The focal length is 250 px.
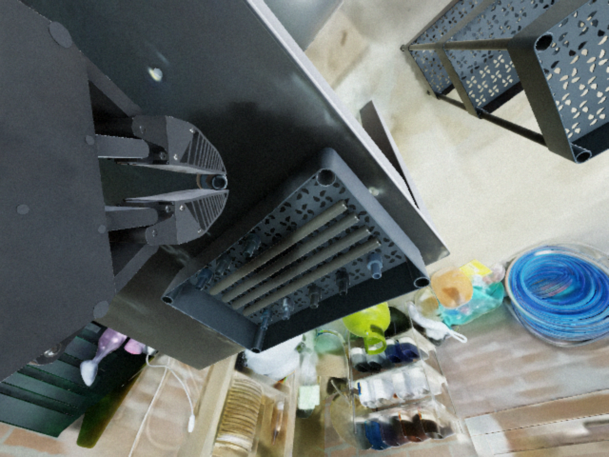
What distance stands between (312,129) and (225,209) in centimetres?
14.7

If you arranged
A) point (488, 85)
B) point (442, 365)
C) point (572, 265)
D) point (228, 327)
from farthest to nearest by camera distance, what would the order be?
point (442, 365), point (572, 265), point (488, 85), point (228, 327)

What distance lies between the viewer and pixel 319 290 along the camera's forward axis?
0.368m

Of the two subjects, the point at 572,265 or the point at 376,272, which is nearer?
the point at 376,272

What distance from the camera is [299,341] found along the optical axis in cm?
154.9

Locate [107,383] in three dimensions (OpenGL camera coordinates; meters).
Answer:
(-0.835, -0.654, -1.046)

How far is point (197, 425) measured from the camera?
1.175 m

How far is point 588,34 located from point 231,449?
177.4 cm

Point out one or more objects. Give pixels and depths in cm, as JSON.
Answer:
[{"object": "white plastic bag", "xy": [441, 328], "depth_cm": 134.2}, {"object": "metallic grey pole", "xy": [301, 231], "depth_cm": 30.0}, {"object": "blue hose coil", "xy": [574, 283], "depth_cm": 119.9}, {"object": "black tiered tray rack", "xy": [538, 29], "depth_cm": 27.5}]

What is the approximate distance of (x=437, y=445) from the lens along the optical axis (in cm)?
123.9

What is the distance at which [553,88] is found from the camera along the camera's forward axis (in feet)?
1.084

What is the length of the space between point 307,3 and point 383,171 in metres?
0.330

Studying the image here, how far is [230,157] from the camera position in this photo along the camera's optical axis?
0.267 meters

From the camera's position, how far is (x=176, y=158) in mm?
121

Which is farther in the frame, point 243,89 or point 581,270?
point 581,270

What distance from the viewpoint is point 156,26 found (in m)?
0.204

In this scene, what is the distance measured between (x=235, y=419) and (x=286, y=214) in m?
1.342

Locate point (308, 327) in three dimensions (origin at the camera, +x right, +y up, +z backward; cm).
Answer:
(0.6, -14.9, -37.2)
